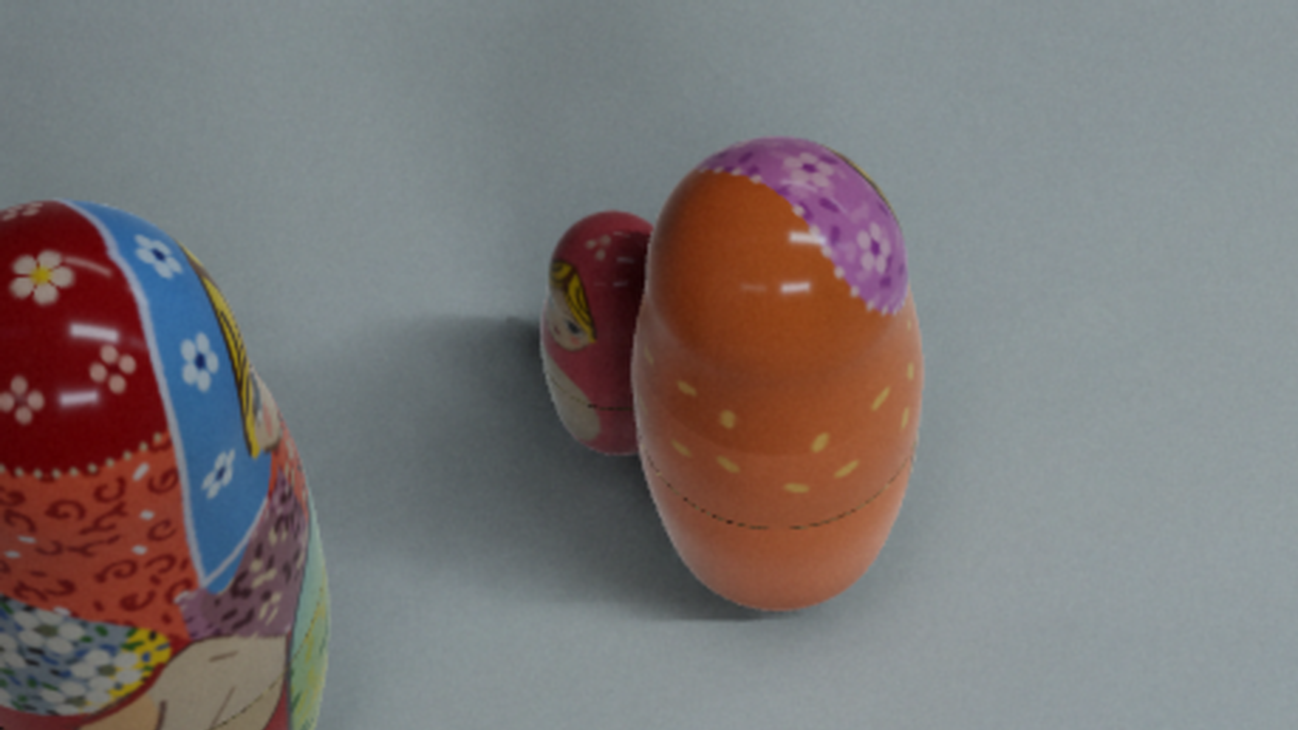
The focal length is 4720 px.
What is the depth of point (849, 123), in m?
0.756
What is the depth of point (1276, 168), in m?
0.757
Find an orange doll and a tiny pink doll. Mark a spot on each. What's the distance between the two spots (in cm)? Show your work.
Orange doll: pixel (742, 423), depth ≈ 65.7 cm
Tiny pink doll: pixel (617, 428), depth ≈ 71.3 cm
Gap in the image plane ≈ 2.3 cm
Depth gap = 71.3 - 65.7 = 5.6 cm
Distance = √(gap in the image plane² + depth gap²) = √(2.3² + 5.6²) = 6.1 cm
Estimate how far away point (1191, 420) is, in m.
0.734
